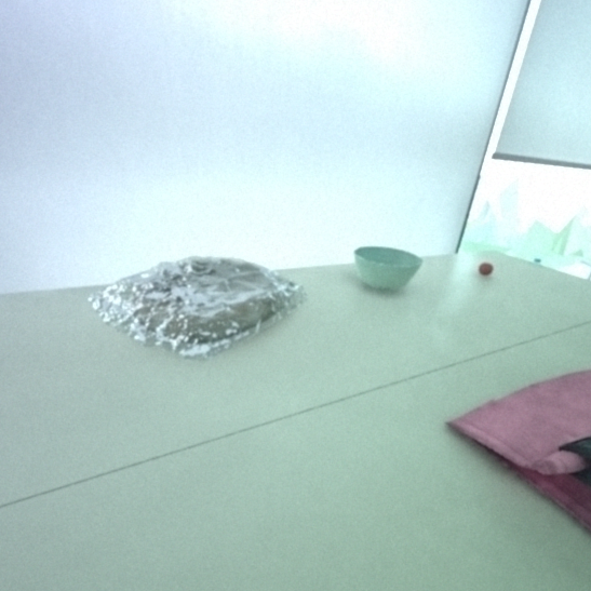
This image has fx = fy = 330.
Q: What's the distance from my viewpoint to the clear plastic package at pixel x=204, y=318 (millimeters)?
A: 408
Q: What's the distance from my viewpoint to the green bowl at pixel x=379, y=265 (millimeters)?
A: 590
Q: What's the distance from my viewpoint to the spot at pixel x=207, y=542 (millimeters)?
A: 210
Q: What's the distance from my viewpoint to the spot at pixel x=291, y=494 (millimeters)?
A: 243
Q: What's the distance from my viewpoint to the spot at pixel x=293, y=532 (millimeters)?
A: 218
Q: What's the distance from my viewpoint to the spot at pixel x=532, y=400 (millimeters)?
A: 339
